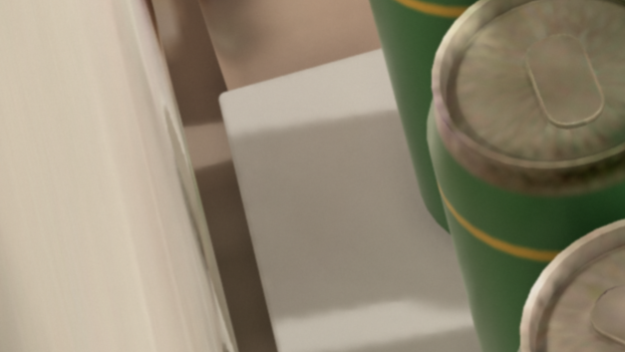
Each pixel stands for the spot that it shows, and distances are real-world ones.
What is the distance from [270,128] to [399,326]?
0.239 ft

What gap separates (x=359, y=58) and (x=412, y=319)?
8.4cm

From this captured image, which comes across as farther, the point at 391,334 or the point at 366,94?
the point at 366,94

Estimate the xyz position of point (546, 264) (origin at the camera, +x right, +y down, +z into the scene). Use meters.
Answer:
(0.046, 0.017, 0.591)

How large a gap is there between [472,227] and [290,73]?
0.193 metres

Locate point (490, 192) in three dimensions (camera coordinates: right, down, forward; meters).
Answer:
(0.035, 0.003, 0.583)

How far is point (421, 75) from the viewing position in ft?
2.160

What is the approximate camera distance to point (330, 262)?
2.353ft

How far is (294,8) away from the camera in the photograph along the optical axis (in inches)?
30.05

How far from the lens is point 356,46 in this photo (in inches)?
30.63

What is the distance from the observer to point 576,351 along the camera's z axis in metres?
0.548

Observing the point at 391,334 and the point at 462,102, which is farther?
the point at 391,334

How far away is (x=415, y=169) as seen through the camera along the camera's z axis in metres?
0.705

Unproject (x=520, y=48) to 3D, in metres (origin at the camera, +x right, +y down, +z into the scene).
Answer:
(0.041, -0.025, 0.597)

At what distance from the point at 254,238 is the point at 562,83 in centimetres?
15.7

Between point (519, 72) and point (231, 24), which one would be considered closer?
point (519, 72)

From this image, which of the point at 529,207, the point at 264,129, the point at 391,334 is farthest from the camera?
the point at 264,129

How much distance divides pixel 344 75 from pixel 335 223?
0.155ft

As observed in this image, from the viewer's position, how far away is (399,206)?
0.724 meters

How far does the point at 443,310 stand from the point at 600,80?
12.7 cm

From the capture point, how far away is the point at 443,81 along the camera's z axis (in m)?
0.594

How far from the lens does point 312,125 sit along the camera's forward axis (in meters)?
0.746

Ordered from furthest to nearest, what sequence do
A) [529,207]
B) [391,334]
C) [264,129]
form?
1. [264,129]
2. [391,334]
3. [529,207]
